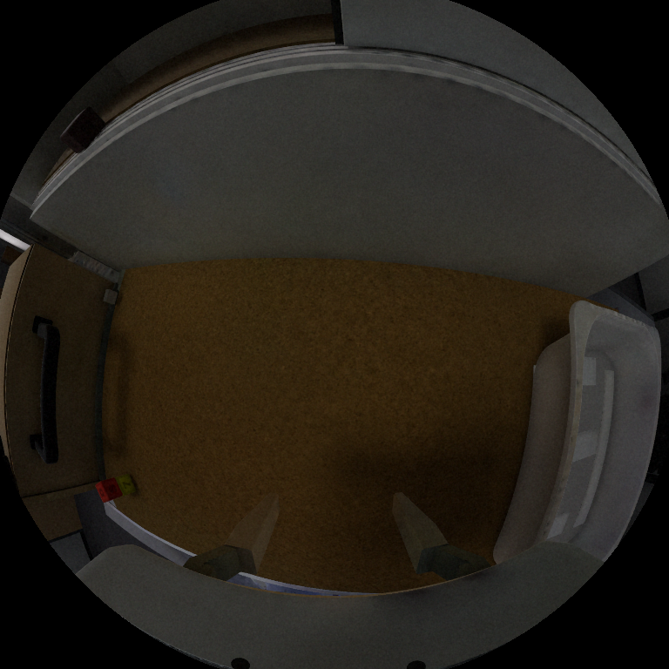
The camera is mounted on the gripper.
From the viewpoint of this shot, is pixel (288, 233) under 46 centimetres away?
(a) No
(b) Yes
b
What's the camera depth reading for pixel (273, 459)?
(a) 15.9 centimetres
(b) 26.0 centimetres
b
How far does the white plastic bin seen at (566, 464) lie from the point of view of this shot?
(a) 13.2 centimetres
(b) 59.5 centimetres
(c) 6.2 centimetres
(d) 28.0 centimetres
a
